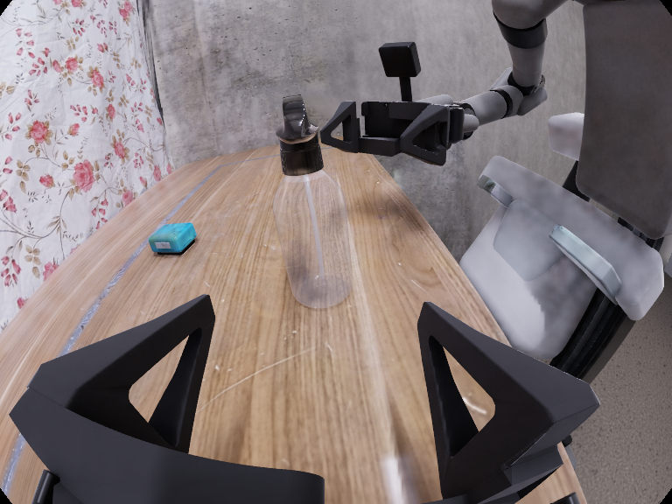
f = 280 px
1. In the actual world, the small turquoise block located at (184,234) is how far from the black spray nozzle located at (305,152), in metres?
0.274 m.
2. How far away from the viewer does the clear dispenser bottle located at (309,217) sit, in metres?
0.202 m.
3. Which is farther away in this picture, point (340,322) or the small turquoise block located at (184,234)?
The small turquoise block located at (184,234).
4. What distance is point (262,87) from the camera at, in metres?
0.946 m.
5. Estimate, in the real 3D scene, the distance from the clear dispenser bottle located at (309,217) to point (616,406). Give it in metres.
1.511 m.
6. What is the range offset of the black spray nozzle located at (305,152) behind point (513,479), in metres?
0.149 m.
